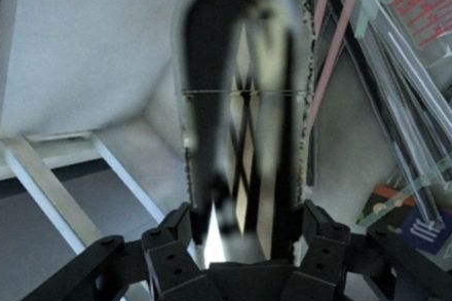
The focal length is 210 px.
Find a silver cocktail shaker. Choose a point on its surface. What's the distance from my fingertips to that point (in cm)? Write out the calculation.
Where the fingertips would meet: pixel (247, 214), depth ≈ 14.9 cm
Silver cocktail shaker: pixel (220, 61), depth ≈ 8.0 cm
Forward = object depth - fingertip depth = 8.0 - 14.9 = -6.9 cm
Right of the fingertips ≈ -0.8 cm
Down from the fingertips ≈ -7.5 cm
Straight-line distance = sqrt(forward^2 + right^2 + down^2) = sqrt((-6.9)^2 + (-0.8)^2 + (-7.5)^2) = 10.2 cm
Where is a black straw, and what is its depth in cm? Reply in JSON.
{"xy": [421, 124], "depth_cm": 14.2}
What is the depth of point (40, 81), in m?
0.149
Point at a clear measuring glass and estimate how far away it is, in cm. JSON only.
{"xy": [449, 21], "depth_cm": 10.7}
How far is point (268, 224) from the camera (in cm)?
10.2
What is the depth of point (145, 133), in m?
0.244
